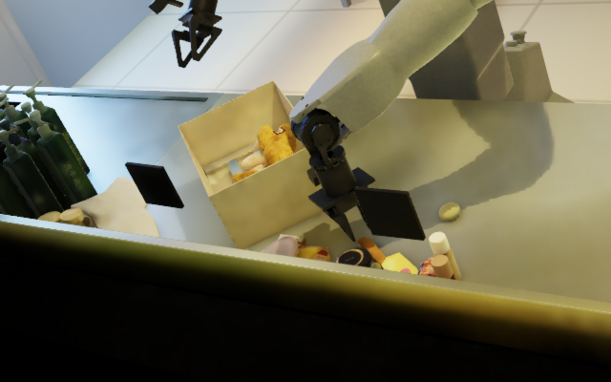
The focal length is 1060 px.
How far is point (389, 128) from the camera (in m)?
2.126
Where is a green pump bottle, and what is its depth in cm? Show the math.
Location: (61, 154)
Opposite edges: (48, 163), (70, 147)
Apparent size = √((70 − 48)² + (163 − 147)²) = 27 px
Physical size ≈ 5.9 cm
Distance = focal length × physical size ÷ apparent size = 1060 × 5.9 ÷ 27 = 231.6 cm
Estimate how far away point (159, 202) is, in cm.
177.8
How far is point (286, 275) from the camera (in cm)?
173.5
